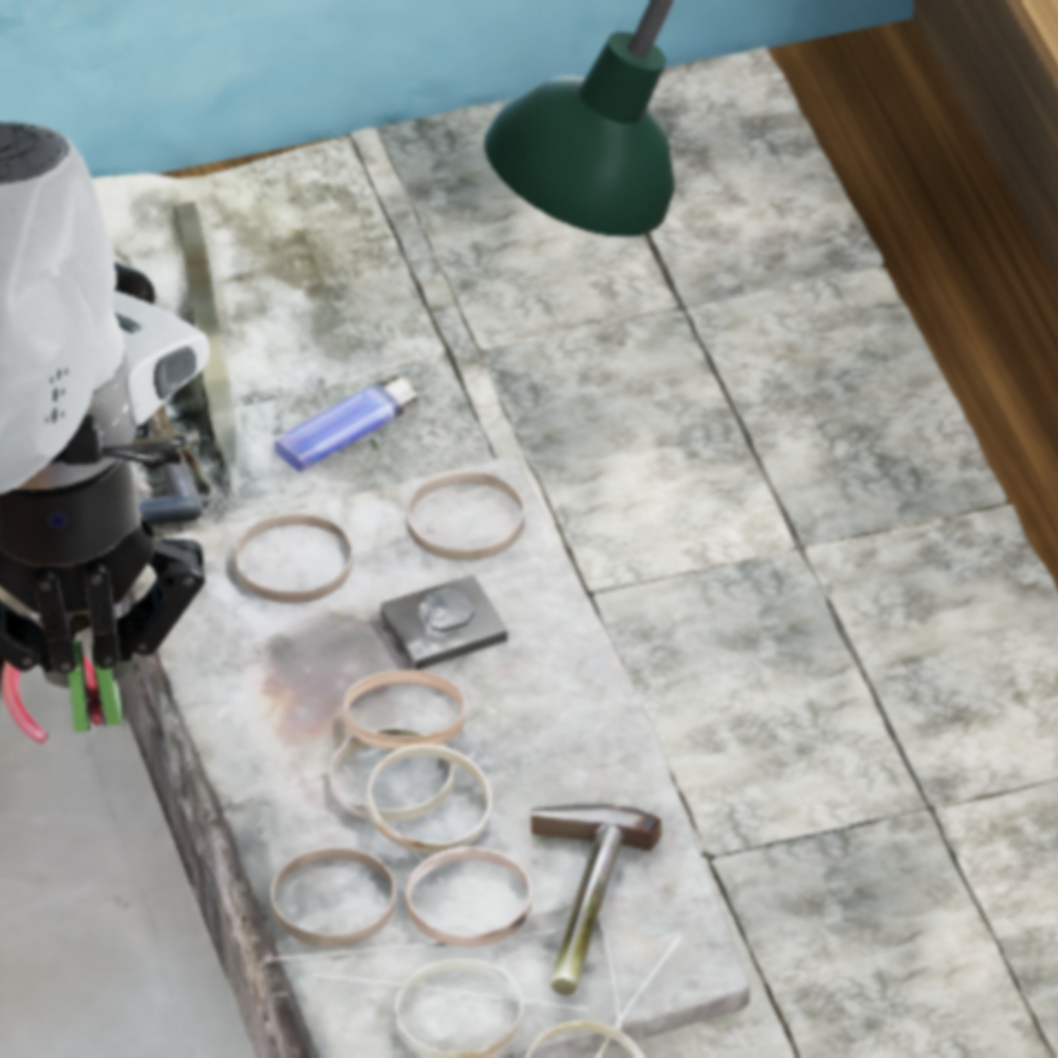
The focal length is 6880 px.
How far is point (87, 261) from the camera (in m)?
3.242
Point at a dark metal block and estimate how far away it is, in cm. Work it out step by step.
Position in the image: (437, 616)
Edge pixels: (395, 638), (491, 606)
Size in pixels = √((491 − 395)² + (638 − 606)²) = 101 px
True size ≈ 5.3 cm
Depth = focal length × true size / size in pixels = 6880 × 5.3 / 101 = 361.0 cm
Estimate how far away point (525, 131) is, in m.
3.278
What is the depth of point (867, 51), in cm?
389.6
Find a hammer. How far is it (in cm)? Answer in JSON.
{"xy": [618, 829], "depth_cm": 336.1}
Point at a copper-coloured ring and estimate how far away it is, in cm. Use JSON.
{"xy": [378, 677], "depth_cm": 345.7}
